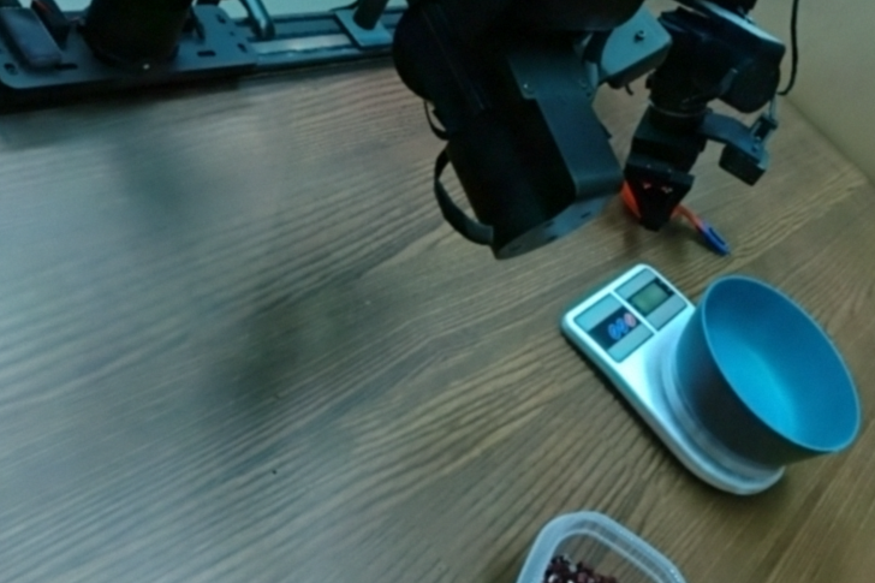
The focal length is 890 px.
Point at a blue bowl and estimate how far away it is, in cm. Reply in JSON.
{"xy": [726, 352], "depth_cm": 81.7}
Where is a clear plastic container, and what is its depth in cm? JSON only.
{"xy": [599, 540], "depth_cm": 57.2}
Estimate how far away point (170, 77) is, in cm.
67.8
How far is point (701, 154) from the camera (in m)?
1.144
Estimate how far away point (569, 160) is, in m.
0.388
